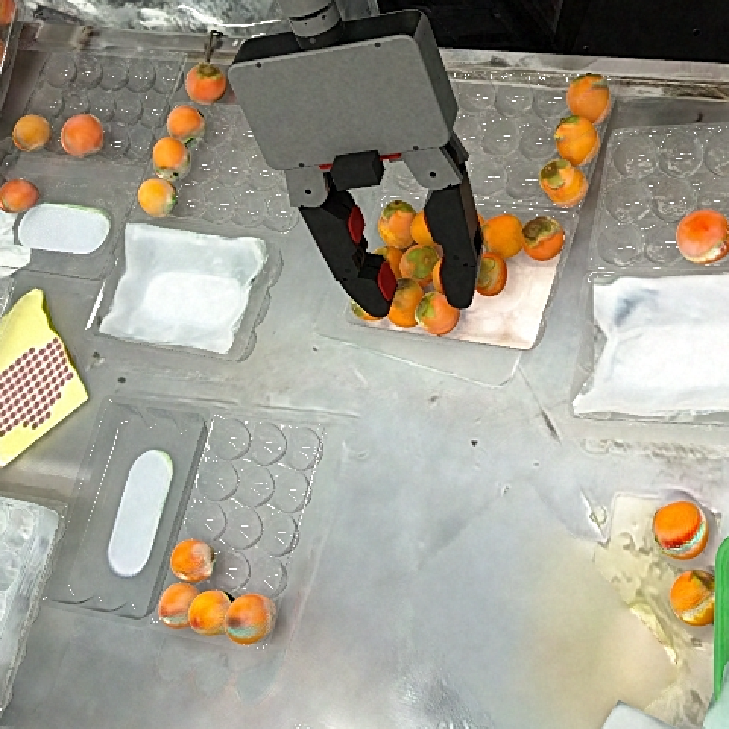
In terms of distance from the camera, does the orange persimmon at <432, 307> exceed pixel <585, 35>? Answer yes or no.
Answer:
no
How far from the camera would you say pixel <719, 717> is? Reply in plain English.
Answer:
About 1.14 meters.
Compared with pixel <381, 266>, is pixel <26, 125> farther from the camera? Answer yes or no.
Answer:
yes
